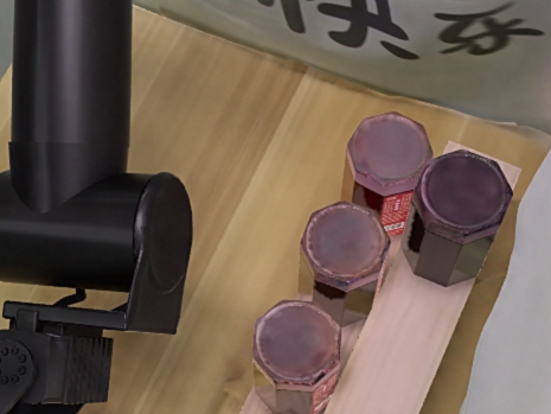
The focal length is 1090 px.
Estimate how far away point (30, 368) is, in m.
0.642
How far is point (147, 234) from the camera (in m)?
0.650
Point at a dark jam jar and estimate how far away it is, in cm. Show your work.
Pixel: (430, 247)
Endpoints: (402, 232), (482, 264)
Size in pixels = √((482 − 402)² + (264 − 232)²) = 86 px
Actual size ≈ 6.6 cm
Depth = focal length × actual size ÷ size in pixels = 1090 × 6.6 ÷ 86 = 83.7 cm
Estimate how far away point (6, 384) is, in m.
0.645
